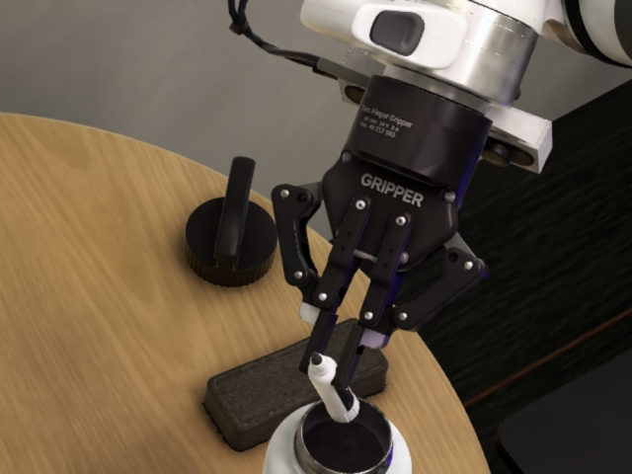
depth of the black lid located at (223, 248): 6.2 ft
the dry erase marker located at (322, 366) z-depth: 4.9 ft
3D dist the black lid located at (223, 248) to the dry erase marker located at (322, 366): 1.3 ft
closer to viewer pixel (92, 205) vs pixel (518, 0): pixel (518, 0)
